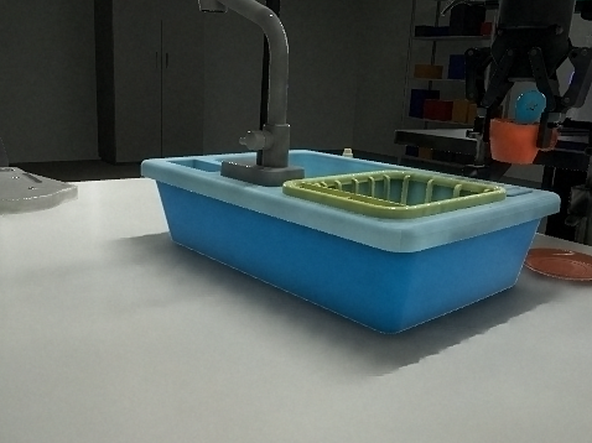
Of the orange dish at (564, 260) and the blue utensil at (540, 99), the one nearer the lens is the blue utensil.
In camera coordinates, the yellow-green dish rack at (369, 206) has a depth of 0.435 metres.
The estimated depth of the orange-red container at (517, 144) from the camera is 0.614 metres.
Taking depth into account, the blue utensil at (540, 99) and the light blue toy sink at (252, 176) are 0.297 metres apart.
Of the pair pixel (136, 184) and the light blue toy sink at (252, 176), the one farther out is pixel (136, 184).
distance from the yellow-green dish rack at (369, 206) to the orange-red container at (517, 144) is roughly 0.264 metres
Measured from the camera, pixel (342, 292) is 0.484 metres away.
